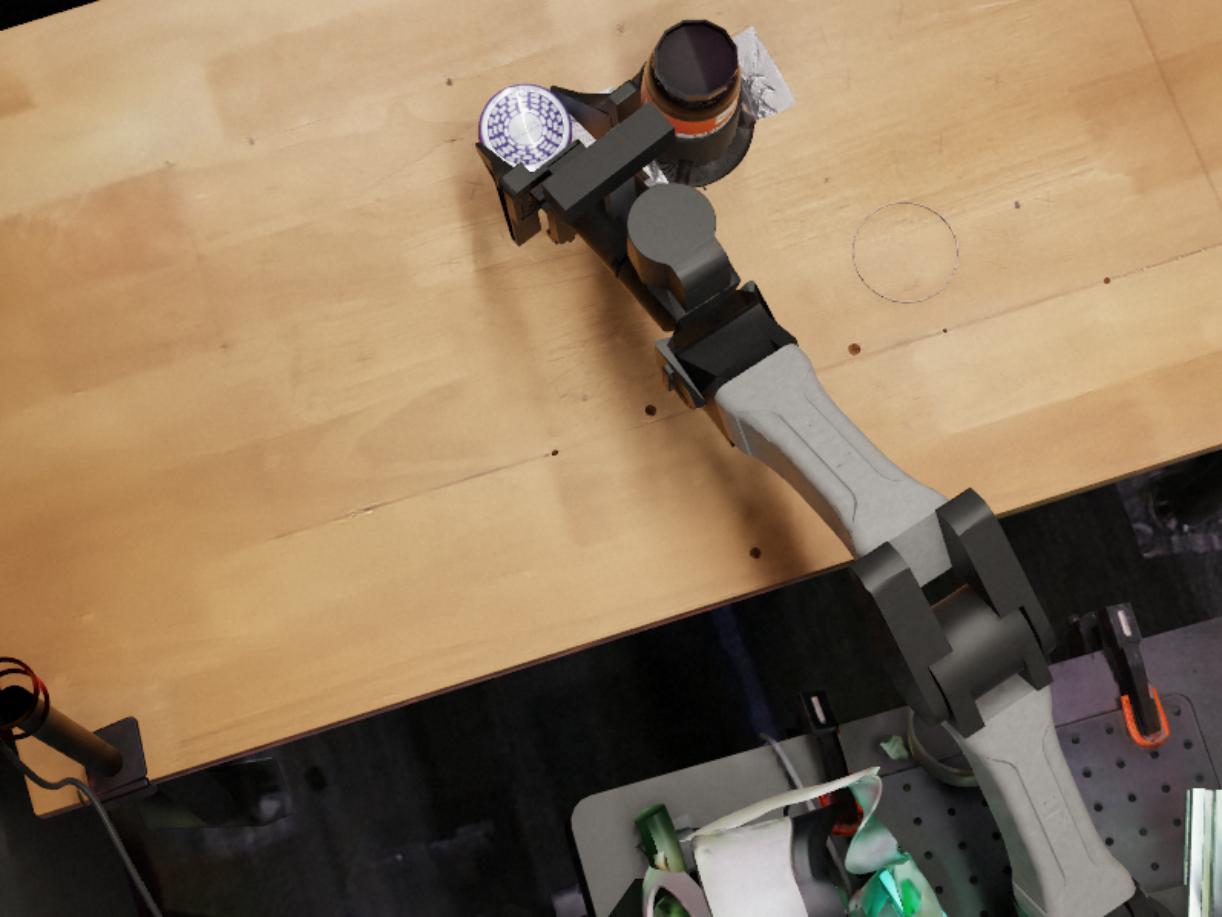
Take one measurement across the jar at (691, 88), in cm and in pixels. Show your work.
True size ≈ 9.0 cm
Edge pixels: (691, 20), (691, 137)
Size in the image = 137 − 20 = 117 px
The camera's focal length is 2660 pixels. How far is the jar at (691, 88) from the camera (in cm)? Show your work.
Distance from the camera = focal length × true size ÷ size in the image = 2660 × 9.0 ÷ 117 = 204.6 cm
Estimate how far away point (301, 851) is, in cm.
276.2
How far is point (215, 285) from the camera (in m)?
2.008
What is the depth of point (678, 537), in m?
1.953
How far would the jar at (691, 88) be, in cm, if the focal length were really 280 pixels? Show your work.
Distance from the camera = focal length × true size ÷ size in the image = 280 × 9.0 ÷ 117 = 21.5 cm
